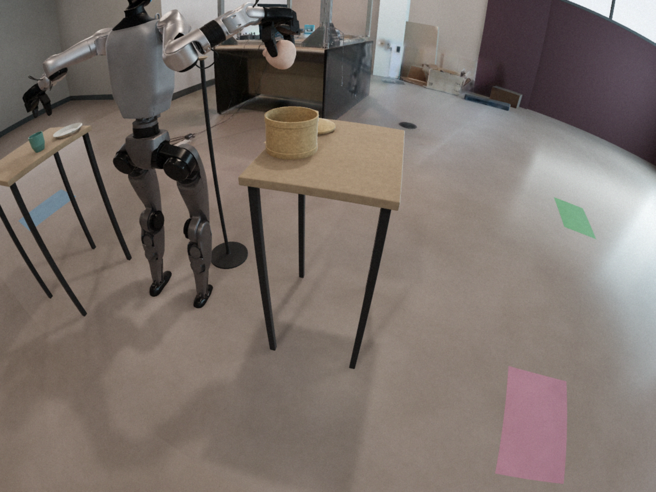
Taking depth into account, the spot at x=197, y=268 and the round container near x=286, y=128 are 757 mm apart.
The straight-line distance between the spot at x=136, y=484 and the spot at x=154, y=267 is 885 mm.
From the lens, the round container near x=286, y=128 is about 699 mm away.
